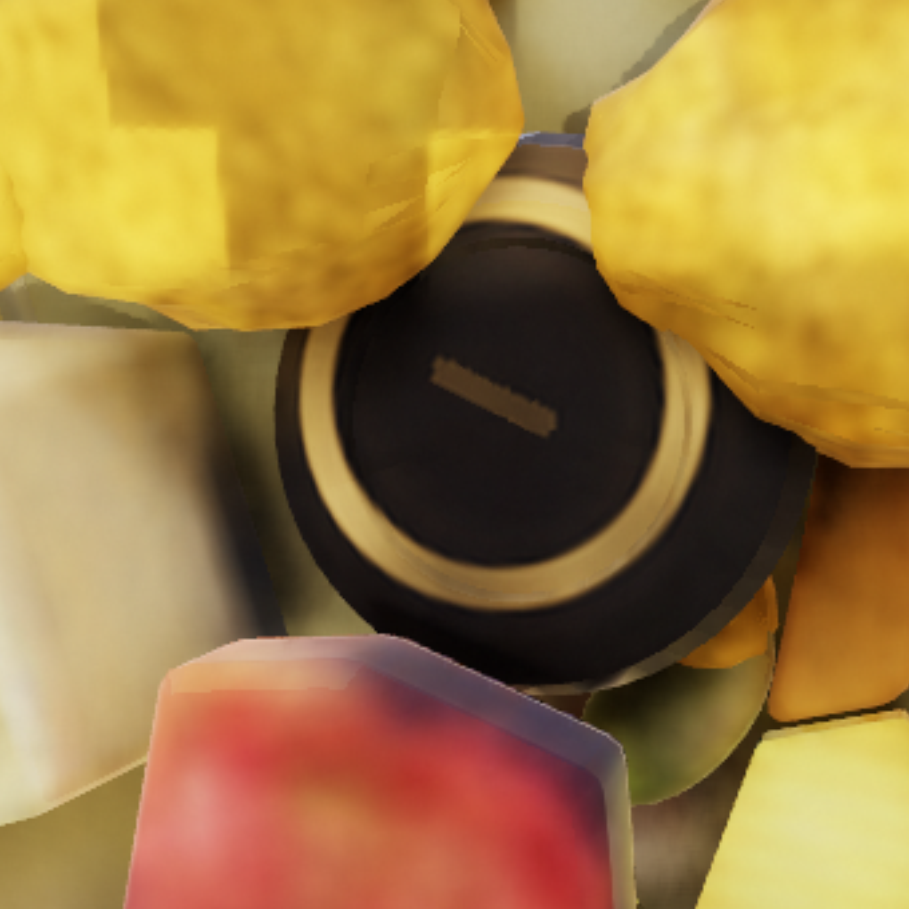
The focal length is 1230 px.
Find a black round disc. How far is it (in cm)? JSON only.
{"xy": [471, 479], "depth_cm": 14.4}
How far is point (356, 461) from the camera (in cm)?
14.9
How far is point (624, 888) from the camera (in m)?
0.124
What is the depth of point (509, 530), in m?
0.144
